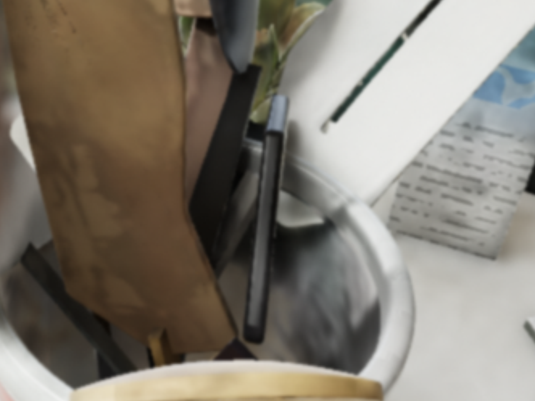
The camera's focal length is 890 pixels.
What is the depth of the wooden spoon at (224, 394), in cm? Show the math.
True size ≈ 5.6 cm
Opposite edges: (69, 394), (383, 394)
Apparent size = 383 - 69 = 314 px
Depth = focal length · true size / apparent size = 890 · 5.6 / 314 = 15.9 cm
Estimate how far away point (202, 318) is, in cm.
28.9
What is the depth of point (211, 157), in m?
0.326
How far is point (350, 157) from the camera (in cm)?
32.6
